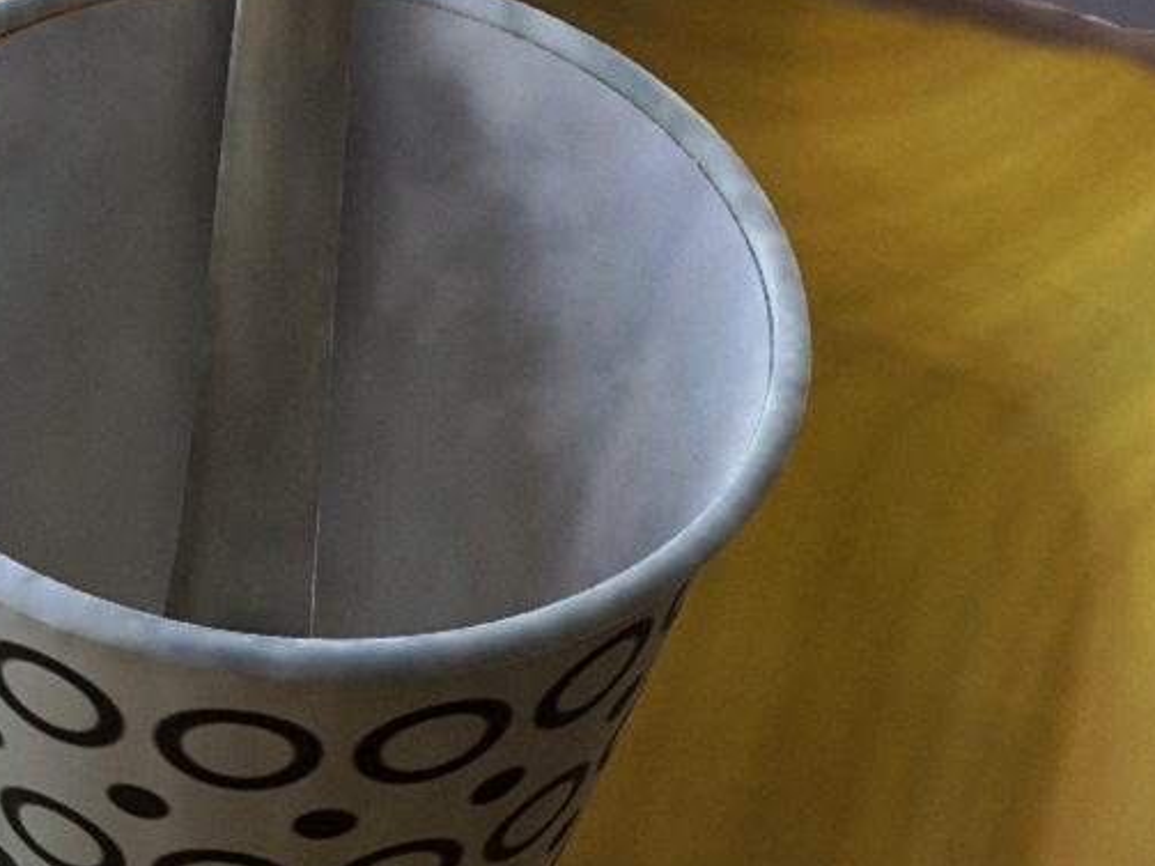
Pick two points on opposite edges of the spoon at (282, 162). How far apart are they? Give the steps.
Physical span ≈ 1.2 cm
Edges: (220, 158), (344, 167)
Span in pixels = √((344 − 220)² + (167 − 158)²) = 124 px
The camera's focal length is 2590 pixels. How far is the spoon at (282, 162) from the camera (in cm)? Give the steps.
Distance from the camera = focal length × physical span / span in pixels = 2590 × 1.2 / 124 = 25.1 cm
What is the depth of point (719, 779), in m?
0.33
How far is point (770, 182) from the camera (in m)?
0.39
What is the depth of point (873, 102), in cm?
38.3
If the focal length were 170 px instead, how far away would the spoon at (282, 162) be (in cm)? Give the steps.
Distance from the camera = focal length × physical span / span in pixels = 170 × 1.2 / 124 = 1.6 cm
